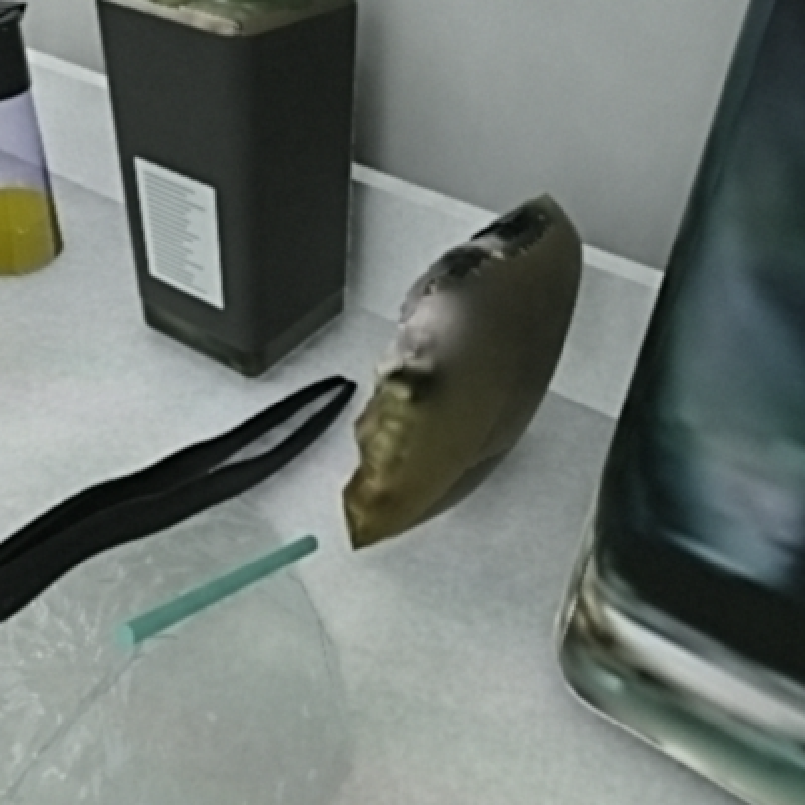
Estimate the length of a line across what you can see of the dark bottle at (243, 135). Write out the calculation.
Physical span ≈ 13.7 cm
Opposite edges: (115, 135), (353, 135)
Apparent span = 353 - 115 = 238 px
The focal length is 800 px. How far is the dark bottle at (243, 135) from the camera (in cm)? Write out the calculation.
Depth = focal length · physical span / apparent span = 800 · 13.7 / 238 = 46.1 cm
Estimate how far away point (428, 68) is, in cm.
48.9
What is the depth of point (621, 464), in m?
0.274
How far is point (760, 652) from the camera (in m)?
0.269
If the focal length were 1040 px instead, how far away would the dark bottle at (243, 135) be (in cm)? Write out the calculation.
Depth = focal length · physical span / apparent span = 1040 · 13.7 / 238 = 59.9 cm
